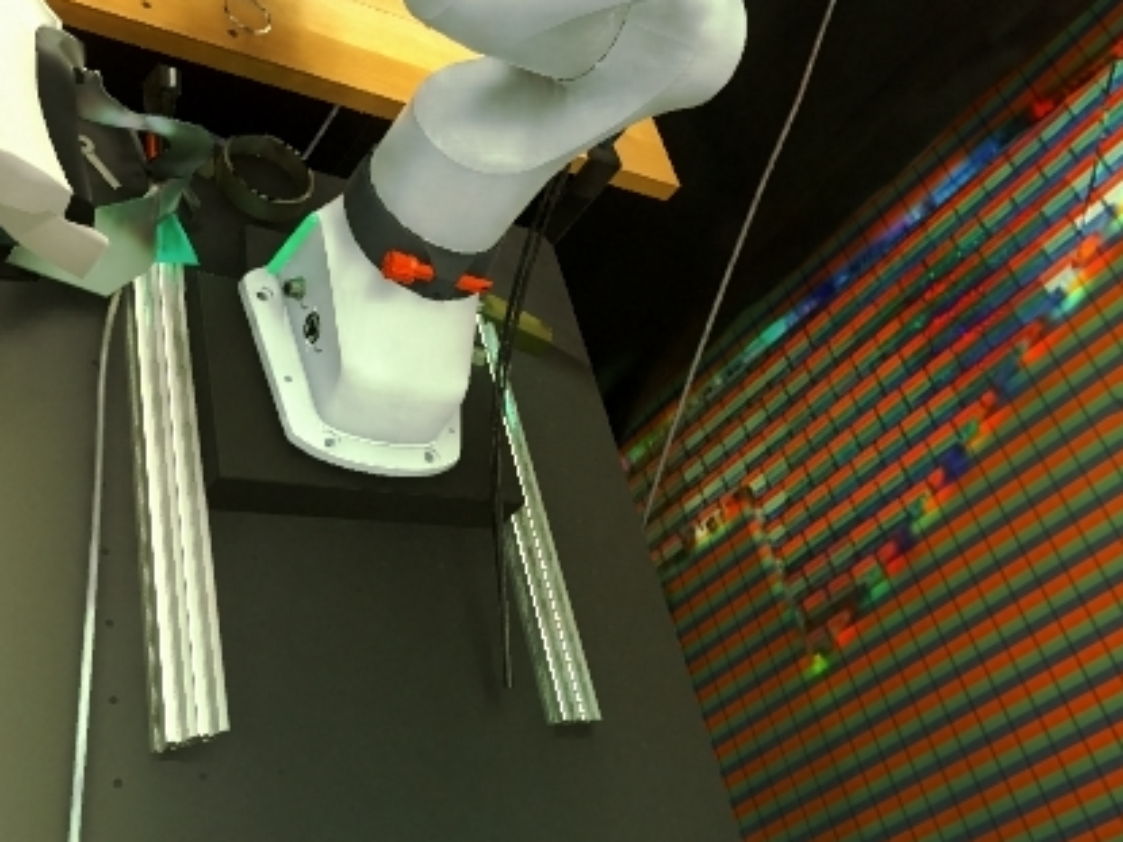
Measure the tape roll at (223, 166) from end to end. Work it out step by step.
Real span ≈ 8.5 cm
Edge pixels: (225, 144), (302, 208)
Span in the image = √((302 − 225)² + (208 − 144)²) = 100 px
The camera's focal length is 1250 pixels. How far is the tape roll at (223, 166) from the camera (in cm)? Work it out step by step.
Distance from the camera = focal length × real span / span in the image = 1250 × 8.5 / 100 = 106.2 cm
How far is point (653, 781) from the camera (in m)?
0.956
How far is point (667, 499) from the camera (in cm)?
180.8
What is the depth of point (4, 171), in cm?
74.1
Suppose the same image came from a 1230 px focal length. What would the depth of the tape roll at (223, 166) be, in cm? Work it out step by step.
Distance from the camera = focal length × real span / span in the image = 1230 × 8.5 / 100 = 104.5 cm
